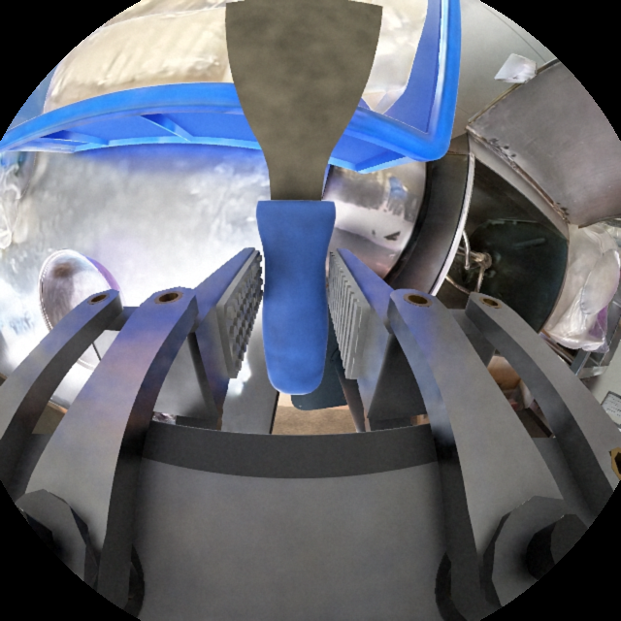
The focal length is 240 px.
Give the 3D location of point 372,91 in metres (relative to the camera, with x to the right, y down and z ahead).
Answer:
(0.046, -0.163, 0.125)

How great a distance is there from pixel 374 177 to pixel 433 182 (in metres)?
0.12

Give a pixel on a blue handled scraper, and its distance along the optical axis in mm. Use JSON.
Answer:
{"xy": [295, 112], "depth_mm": 67}

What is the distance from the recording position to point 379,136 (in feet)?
0.35

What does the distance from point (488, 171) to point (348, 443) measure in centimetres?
50.8

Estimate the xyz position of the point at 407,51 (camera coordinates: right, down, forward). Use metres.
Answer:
(0.067, -0.180, 0.090)

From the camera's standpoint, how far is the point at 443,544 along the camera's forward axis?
0.01 m

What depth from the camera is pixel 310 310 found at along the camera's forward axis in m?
0.10

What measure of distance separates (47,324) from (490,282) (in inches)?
38.17

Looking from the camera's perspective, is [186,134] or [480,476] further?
[186,134]

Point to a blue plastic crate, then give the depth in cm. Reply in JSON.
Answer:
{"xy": [132, 123], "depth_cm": 13.2}

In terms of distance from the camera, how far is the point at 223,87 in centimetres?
8.6

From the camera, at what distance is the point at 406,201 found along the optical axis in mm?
311

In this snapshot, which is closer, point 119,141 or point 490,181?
point 119,141

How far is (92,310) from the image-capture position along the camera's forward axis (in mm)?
35

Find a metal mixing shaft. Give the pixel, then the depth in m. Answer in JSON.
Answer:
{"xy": [479, 259], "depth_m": 0.554}

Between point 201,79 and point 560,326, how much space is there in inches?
32.05

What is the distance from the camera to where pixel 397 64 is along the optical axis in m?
0.10

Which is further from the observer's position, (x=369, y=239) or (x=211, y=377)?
(x=369, y=239)

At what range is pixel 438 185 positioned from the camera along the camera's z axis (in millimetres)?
311
